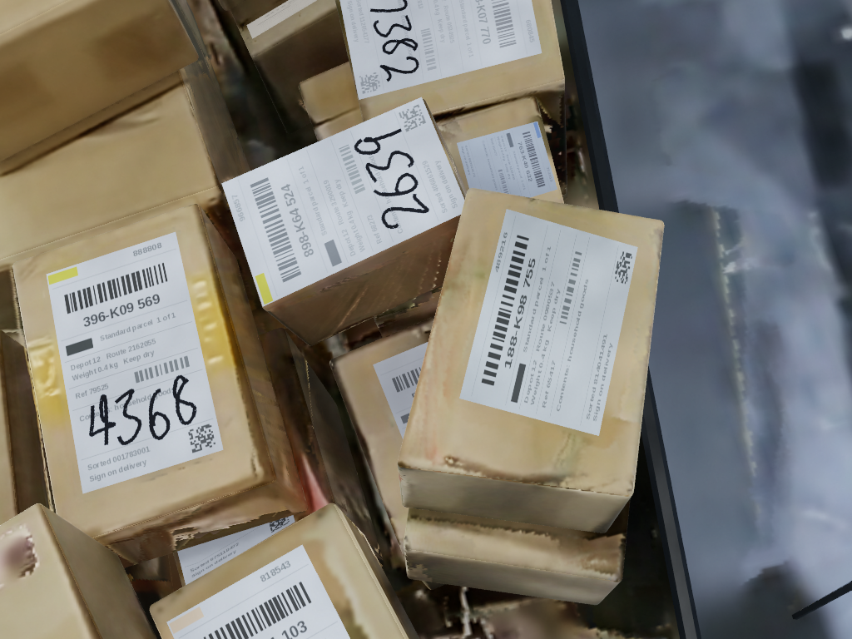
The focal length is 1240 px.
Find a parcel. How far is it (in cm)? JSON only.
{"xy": [575, 331], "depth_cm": 58.3}
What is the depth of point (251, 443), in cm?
63.6
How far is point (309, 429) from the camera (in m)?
0.72
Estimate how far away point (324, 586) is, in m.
0.59
